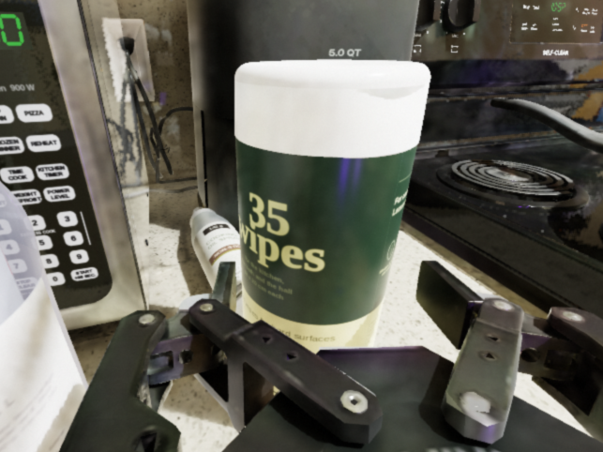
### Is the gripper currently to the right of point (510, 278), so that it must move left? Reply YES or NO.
NO

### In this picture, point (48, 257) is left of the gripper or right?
left

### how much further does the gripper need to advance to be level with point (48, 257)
about 54 millimeters

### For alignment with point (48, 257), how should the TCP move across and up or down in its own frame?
left by 176 millimeters / down by 16 millimeters

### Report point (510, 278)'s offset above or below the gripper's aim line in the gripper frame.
down by 87 millimeters

